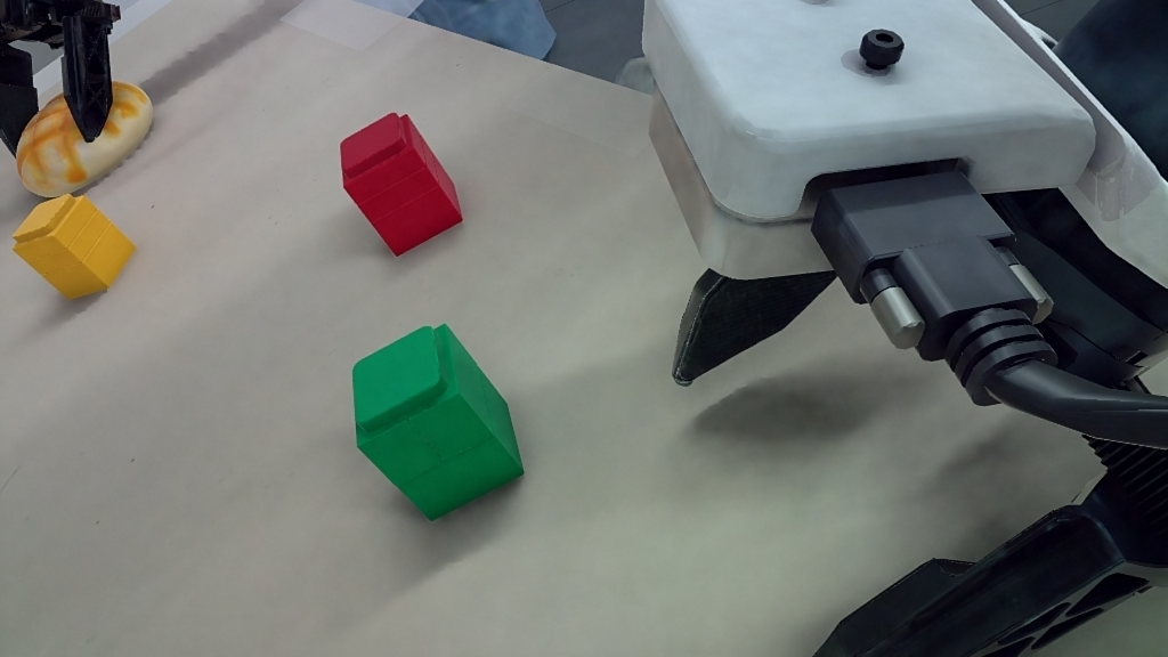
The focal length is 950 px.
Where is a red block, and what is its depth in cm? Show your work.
Location: (407, 212)
Edge pixels: (361, 130), (432, 237)
Span in the image = sqrt((432 - 361)^2 + (237 - 130)^2) = 128 px
Actual span ≈ 5.1 cm
Depth = focal length * actual span / span in the image = 950 * 5.1 / 128 = 37.9 cm
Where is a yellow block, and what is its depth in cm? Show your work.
Location: (72, 262)
Edge pixels: (33, 209), (114, 281)
Span in the image = sqrt((114 - 33)^2 + (281 - 209)^2) = 108 px
Actual span ≈ 5.4 cm
Depth = focal length * actual span / span in the image = 950 * 5.4 / 108 = 47.5 cm
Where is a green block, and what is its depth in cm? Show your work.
Location: (439, 453)
Edge pixels: (388, 344), (472, 500)
Span in the image = sqrt((472 - 388)^2 + (500 - 344)^2) = 177 px
Actual span ≈ 5.1 cm
Depth = focal length * actual span / span in the image = 950 * 5.1 / 177 = 27.4 cm
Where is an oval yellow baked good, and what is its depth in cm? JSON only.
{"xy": [55, 148], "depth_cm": 60.4}
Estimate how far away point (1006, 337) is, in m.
0.103
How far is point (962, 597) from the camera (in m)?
0.162
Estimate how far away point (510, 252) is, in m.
0.356
